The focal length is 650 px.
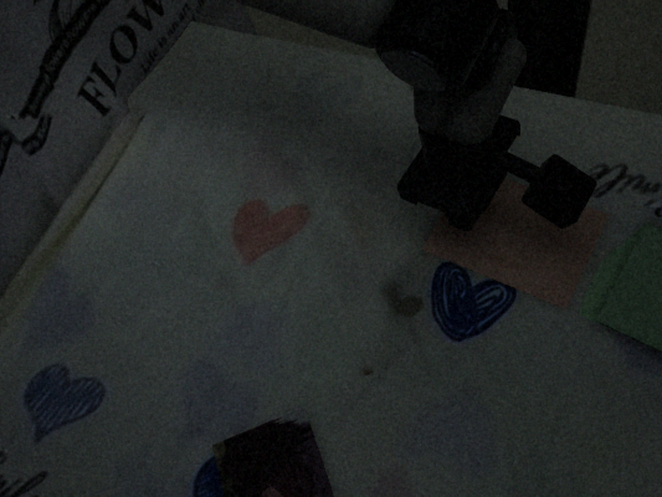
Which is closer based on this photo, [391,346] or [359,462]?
[359,462]

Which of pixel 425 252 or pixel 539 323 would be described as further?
pixel 425 252

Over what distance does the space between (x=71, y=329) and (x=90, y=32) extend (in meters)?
0.32

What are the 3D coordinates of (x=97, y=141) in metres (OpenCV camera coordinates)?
(-0.259, -0.119, 0.731)

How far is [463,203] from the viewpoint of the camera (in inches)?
20.47

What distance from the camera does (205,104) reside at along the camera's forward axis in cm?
77.2

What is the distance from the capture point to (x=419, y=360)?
1.894 feet

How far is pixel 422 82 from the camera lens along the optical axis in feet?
1.39

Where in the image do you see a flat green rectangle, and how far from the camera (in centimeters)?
(655,307), 54.6 centimeters

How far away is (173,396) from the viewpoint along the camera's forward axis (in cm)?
61.2

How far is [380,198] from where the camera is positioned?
2.174ft

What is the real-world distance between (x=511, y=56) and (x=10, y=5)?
46.4cm

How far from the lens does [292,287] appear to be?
0.64 meters

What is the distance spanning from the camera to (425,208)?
646mm

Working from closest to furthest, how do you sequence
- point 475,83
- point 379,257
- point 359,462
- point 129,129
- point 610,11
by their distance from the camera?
1. point 475,83
2. point 359,462
3. point 379,257
4. point 129,129
5. point 610,11

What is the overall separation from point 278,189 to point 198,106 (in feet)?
0.54

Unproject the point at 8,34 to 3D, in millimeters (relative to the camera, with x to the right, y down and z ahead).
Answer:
(-299, -198, 610)

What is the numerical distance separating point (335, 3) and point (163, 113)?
1.336 ft
